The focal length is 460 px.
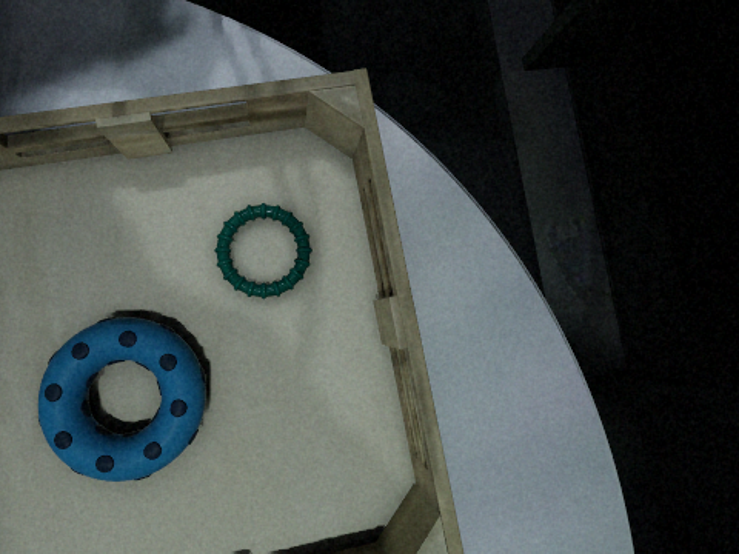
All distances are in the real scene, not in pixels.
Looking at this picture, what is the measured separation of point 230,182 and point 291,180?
0.042m

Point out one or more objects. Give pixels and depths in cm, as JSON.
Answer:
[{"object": "green ring", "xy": [248, 214], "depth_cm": 29.3}, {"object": "blue ring toy", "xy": [77, 431], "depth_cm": 24.7}]

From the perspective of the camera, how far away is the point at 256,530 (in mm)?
285

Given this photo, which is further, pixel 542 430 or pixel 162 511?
pixel 542 430

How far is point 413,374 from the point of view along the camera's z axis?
262mm

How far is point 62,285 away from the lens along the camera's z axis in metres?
0.276

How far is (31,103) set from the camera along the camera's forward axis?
0.285 m

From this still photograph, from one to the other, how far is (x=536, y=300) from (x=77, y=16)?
1.239 ft

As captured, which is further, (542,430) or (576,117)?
(576,117)

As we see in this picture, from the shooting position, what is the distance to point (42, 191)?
0.914 ft

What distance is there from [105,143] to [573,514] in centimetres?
39.8

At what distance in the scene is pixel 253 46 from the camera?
31.8cm

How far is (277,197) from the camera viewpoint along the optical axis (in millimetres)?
308

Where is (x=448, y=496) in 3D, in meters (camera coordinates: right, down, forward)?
(0.043, 0.122, 0.259)

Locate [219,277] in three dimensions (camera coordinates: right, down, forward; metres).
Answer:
(-0.100, 0.000, 0.295)

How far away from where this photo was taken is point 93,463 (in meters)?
0.245

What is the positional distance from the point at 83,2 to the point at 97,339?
0.236 m

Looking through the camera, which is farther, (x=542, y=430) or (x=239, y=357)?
(x=542, y=430)
